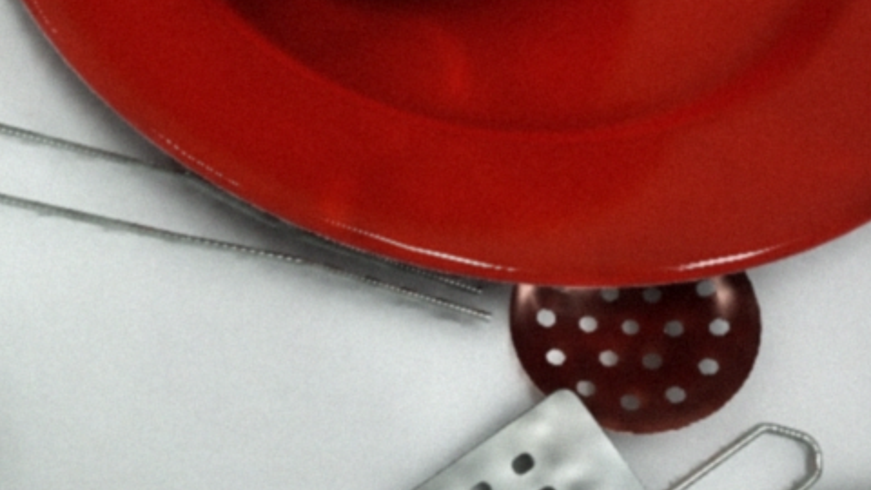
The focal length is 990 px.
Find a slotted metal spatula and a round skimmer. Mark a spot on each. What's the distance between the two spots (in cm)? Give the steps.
Slotted metal spatula: pixel (583, 481), depth ~ 18.1 cm
Round skimmer: pixel (655, 420), depth ~ 18.7 cm
Difference across the image ~ 1.8 cm
Depth difference = 18.7 - 18.1 = 0.6 cm
Total distance = sqrt(difference across the image**2 + depth difference**2) = sqrt(1.8**2 + 0.6**2) = 1.9 cm
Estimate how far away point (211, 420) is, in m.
0.19
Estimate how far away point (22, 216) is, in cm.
20.7
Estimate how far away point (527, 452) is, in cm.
18.4
